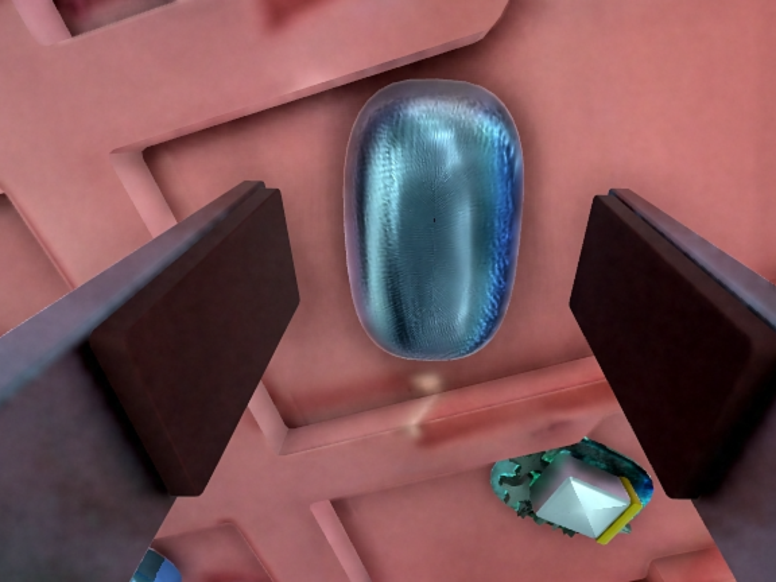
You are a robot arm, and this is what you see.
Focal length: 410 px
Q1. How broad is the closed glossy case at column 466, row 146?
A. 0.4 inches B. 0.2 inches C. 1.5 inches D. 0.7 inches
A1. C.

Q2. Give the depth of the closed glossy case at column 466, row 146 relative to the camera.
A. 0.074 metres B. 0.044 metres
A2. A.

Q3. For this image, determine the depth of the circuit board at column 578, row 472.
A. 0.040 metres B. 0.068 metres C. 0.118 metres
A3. C.

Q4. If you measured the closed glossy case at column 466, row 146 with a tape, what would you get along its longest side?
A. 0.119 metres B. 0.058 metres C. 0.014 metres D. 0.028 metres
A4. B.

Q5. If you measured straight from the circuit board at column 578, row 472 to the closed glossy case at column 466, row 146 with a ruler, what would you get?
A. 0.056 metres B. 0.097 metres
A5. B.

